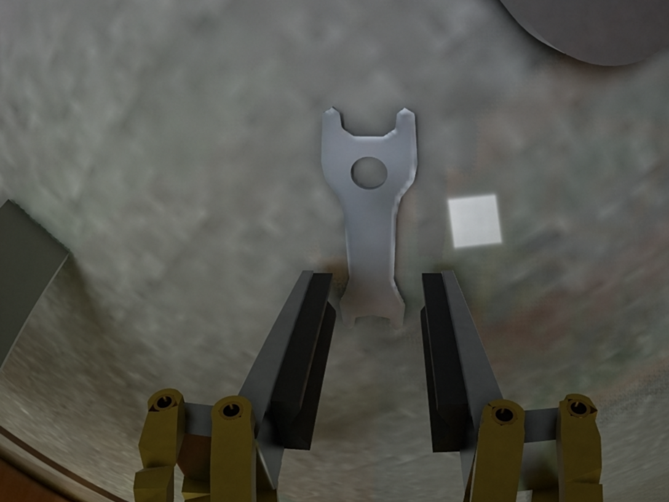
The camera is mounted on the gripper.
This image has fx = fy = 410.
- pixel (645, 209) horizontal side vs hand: Right.
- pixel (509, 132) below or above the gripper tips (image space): Above.
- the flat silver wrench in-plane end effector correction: Left 1 mm, up 19 mm.
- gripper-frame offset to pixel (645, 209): Right 115 mm, up 35 mm, forward 10 mm.
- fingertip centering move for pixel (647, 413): Right 209 mm, down 143 mm.
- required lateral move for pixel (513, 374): Right.
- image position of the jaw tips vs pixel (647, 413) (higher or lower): Higher.
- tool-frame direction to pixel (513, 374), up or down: Down.
